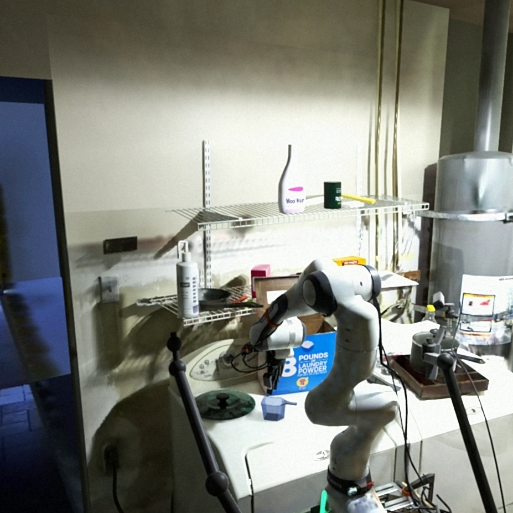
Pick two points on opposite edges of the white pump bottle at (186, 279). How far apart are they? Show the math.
True size ≈ 29.7 cm
Endpoints: (185, 241), (188, 318)
Size in pixels = √((188 - 185)² + (318 - 241)²) = 77 px
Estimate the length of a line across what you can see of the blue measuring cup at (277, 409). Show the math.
True size ≈ 8.6 cm
Endpoints: (277, 421), (279, 397)
Size in pixels = √((279 - 277)² + (421 - 397)²) = 24 px
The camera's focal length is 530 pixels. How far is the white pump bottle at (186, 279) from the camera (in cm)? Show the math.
Distance from the camera = focal length × true size / size in pixels = 530 × 29.7 / 77 = 204.4 cm
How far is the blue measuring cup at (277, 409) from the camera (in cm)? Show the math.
Distance from the camera = focal length × true size / size in pixels = 530 × 8.6 / 24 = 189.9 cm
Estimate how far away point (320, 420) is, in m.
1.382
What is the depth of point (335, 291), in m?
1.317
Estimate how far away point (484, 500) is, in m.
1.380
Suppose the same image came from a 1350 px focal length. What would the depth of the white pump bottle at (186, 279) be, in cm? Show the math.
Distance from the camera = focal length × true size / size in pixels = 1350 × 29.7 / 77 = 520.7 cm
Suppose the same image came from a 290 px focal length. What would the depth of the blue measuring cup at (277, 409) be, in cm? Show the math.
Distance from the camera = focal length × true size / size in pixels = 290 × 8.6 / 24 = 103.9 cm
